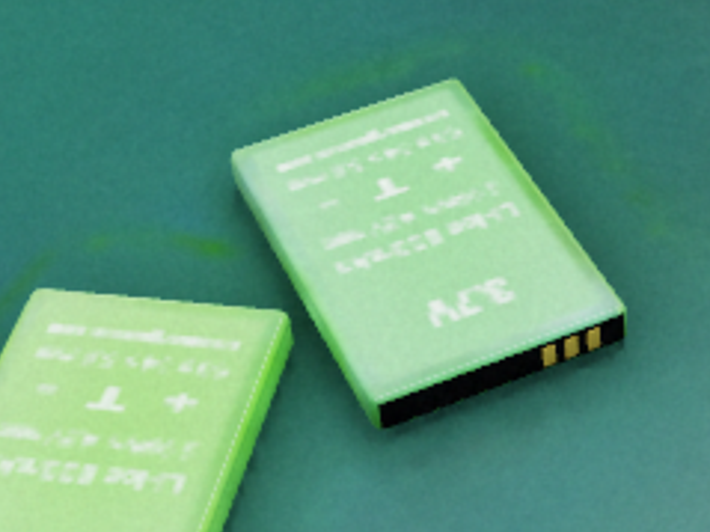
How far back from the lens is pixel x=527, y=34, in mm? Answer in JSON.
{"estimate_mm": 311}
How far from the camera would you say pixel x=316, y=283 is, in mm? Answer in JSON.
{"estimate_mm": 269}
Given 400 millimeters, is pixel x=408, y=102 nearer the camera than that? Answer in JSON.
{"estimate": true}
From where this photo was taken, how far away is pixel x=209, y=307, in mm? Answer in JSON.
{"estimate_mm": 268}
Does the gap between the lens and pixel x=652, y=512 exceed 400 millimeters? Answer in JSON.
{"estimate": false}
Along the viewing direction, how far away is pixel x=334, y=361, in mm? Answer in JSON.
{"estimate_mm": 267}
